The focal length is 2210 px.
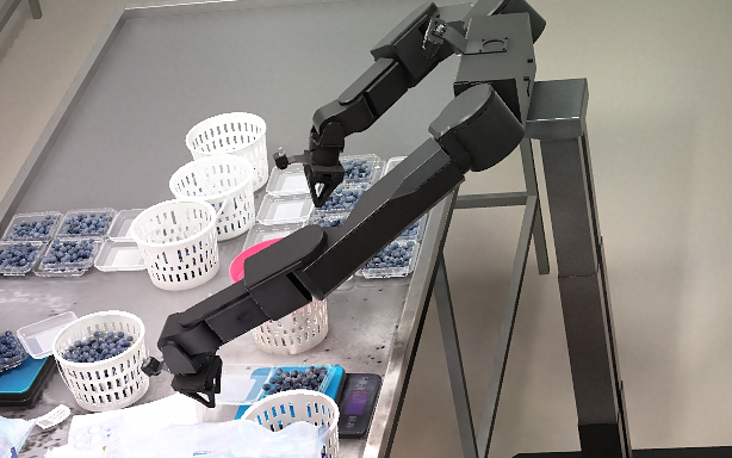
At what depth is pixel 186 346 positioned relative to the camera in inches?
155.20

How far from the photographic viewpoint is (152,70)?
5445mm

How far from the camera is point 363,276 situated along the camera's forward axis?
447.0cm

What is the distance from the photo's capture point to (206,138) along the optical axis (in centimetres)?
509.1

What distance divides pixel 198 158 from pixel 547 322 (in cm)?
127.2

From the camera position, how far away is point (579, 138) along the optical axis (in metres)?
4.033

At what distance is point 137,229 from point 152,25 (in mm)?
1223

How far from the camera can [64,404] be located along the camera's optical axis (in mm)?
4253

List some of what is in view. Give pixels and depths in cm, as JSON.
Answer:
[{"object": "blueberries", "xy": [69, 257], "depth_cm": 466.1}, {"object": "white basket", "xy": [146, 249], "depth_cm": 450.1}]

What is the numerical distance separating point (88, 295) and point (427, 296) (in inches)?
28.53

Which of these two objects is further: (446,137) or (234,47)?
(234,47)

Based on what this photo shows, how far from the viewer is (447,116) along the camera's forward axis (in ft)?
12.660

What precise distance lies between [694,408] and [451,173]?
5.628 feet

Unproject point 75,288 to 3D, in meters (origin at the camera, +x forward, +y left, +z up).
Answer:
(4.618, 0.607, -0.123)

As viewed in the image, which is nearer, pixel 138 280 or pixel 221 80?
pixel 138 280

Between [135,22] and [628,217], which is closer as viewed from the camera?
[135,22]

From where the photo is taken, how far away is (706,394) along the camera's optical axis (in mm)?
5373

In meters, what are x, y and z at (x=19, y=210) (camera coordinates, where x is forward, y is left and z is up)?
(4.947, 0.775, 0.041)
